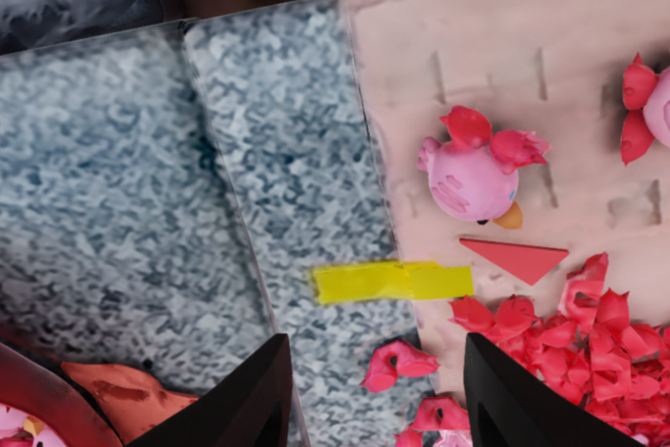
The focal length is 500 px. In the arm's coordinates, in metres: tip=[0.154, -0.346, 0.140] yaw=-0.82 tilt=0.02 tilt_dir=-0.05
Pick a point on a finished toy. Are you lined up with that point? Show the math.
Finished toy: at (486, 191)
Spot straight below the gripper: (369, 205)
Gap right in the picture ≈ 0.035 m
Gap up in the picture ≈ 0.019 m
Picture right, in the arm's axes = (cos(yaw), sin(yaw)) = (cos(-0.82), sin(-0.82)) = (0.682, -0.731)
Picture up, in the arm's axes = (-sin(yaw), cos(yaw)) = (0.731, 0.682)
Move = gap right × picture right + gap up × picture up = 0.035 × (0.682, -0.731) + 0.019 × (0.731, 0.682) = (0.038, -0.013) m
Goal = tip + move = (0.154, -0.346) + (0.038, -0.013) = (0.192, -0.359) m
Length of the move = √(0.038² + (-0.013)²) = 0.040 m
Lined up (within 0.02 m)? 0.040 ≥ 0.02, so no
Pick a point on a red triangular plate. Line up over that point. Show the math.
Red triangular plate: at (535, 257)
Spot straight below the gripper: (369, 205)
Gap right in the picture ≈ 0.063 m
Gap up in the picture ≈ -0.019 m
Picture right, in the arm's axes = (cos(yaw), sin(yaw)) = (cos(-0.82), sin(-0.82)) = (0.682, -0.731)
Picture up, in the arm's axes = (-sin(yaw), cos(yaw)) = (0.731, 0.682)
Move = gap right × picture right + gap up × picture up = 0.063 × (0.682, -0.731) + (-0.019) × (0.731, 0.682) = (0.029, -0.059) m
Goal = tip + move = (0.154, -0.346) + (0.029, -0.059) = (0.183, -0.405) m
Length of the move = √(0.029² + (-0.059)²) = 0.066 m
Already lined up (within 0.02 m)? 0.066 ≥ 0.02, so no
